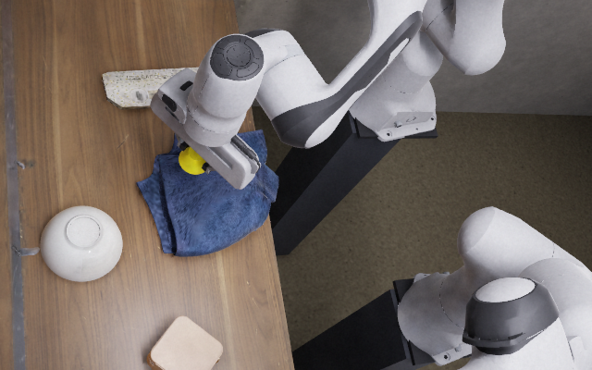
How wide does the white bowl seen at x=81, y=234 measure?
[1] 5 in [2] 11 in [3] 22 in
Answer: [1] 5 in
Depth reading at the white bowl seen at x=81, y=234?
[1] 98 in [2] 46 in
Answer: [2] 46 in
